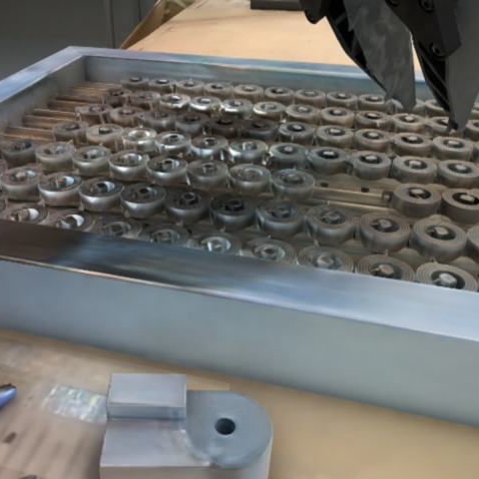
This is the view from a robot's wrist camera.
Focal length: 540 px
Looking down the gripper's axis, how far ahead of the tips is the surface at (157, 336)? approximately 8.3 centimetres
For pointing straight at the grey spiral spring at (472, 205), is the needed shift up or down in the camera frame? up
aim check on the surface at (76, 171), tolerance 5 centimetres no
